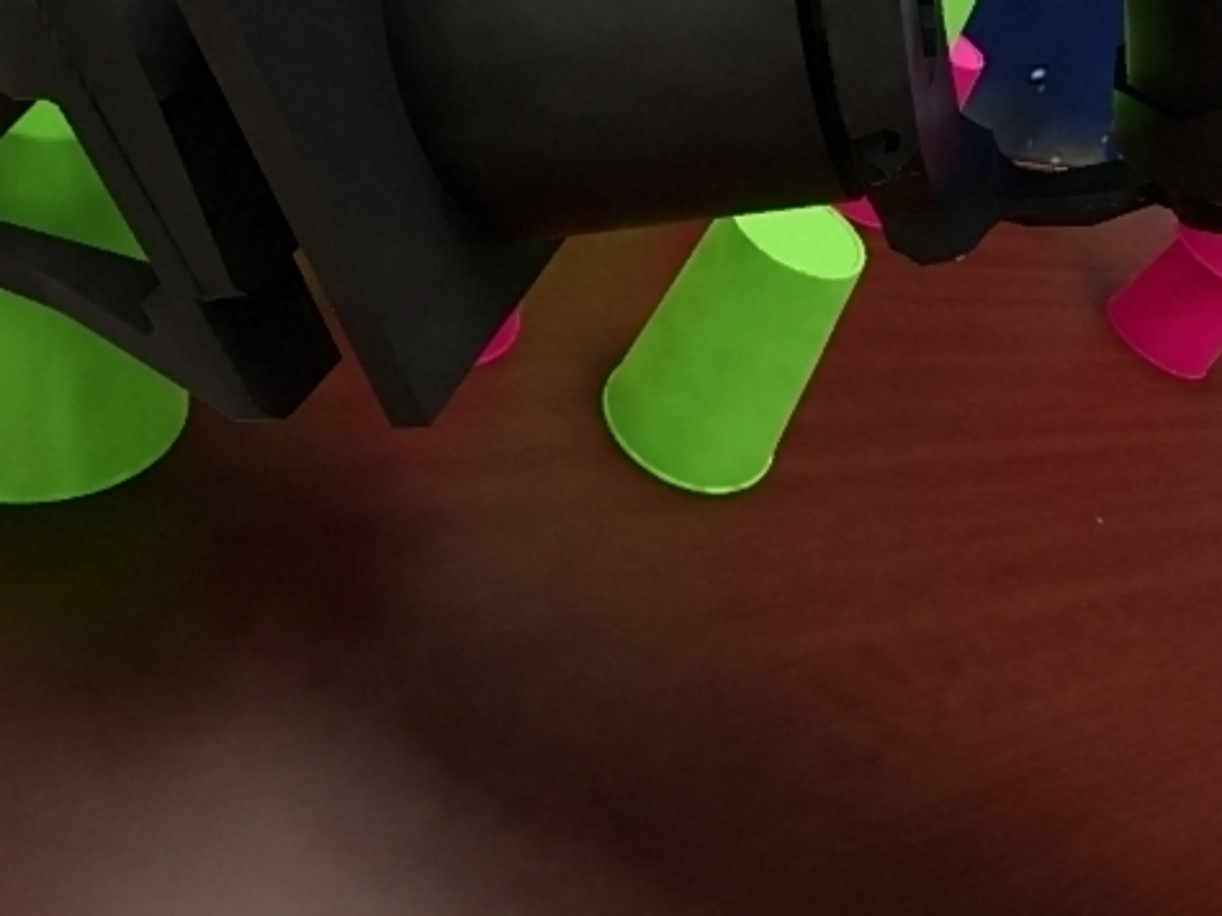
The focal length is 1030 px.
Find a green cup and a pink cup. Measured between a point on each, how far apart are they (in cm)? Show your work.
Green cup: at (672, 410), depth ≈ 30.4 cm
Pink cup: at (1164, 330), depth ≈ 49.8 cm
Difference across the image ≈ 22.7 cm
Depth difference = 49.8 − 30.4 = 19.4 cm
Straight-line distance = √(difference across the image² + depth difference²) = √(22.7² + 19.4²) = 29.9 cm
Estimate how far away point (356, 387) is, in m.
0.29
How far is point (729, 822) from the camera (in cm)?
24.8
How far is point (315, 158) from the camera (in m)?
0.12
